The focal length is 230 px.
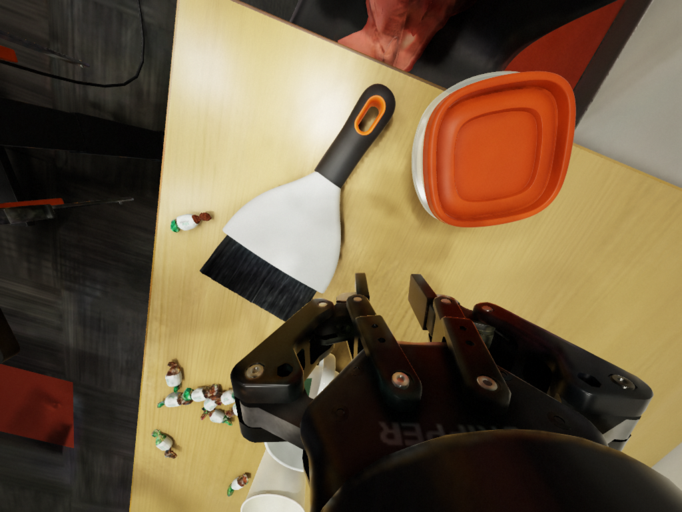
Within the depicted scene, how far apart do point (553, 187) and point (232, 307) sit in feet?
1.28

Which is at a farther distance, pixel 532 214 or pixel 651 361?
pixel 651 361

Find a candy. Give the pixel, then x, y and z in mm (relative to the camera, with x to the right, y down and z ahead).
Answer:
(172, 379), at (-264, 193, 363)

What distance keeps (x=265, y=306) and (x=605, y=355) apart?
502mm

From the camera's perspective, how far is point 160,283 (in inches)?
12.97

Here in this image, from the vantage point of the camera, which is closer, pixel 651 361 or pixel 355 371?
pixel 355 371

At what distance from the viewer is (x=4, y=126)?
0.36 metres

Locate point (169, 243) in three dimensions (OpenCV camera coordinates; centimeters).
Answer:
(-22.9, -1.7, 31.0)

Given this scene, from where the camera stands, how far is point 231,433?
0.42 meters

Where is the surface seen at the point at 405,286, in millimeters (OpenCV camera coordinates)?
(89, 42, 321)

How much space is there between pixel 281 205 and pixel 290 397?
0.22 m

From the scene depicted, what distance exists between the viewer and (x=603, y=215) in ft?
0.93

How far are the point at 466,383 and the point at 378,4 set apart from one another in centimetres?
51.3

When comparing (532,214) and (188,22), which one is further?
(188,22)

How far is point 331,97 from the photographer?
0.25 meters

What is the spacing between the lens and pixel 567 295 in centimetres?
31.8

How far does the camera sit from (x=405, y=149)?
0.27 m

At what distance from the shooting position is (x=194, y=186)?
0.28 meters
